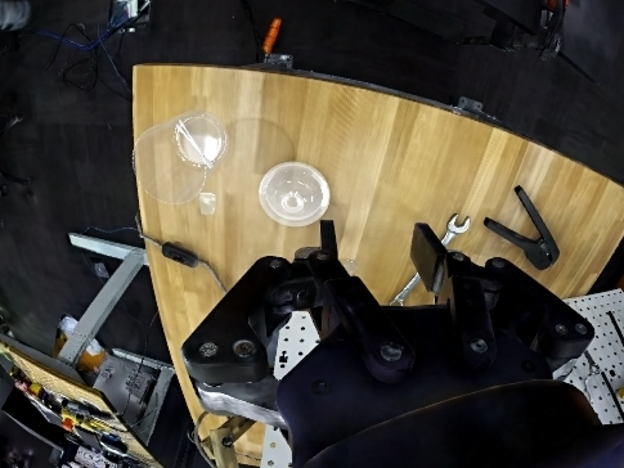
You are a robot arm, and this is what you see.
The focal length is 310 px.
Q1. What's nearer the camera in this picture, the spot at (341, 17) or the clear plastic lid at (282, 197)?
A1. the clear plastic lid at (282, 197)

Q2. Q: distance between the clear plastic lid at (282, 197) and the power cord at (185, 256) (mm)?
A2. around 193 mm

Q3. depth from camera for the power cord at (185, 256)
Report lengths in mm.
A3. around 458 mm

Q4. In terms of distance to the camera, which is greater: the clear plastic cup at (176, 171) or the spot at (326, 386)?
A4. the clear plastic cup at (176, 171)

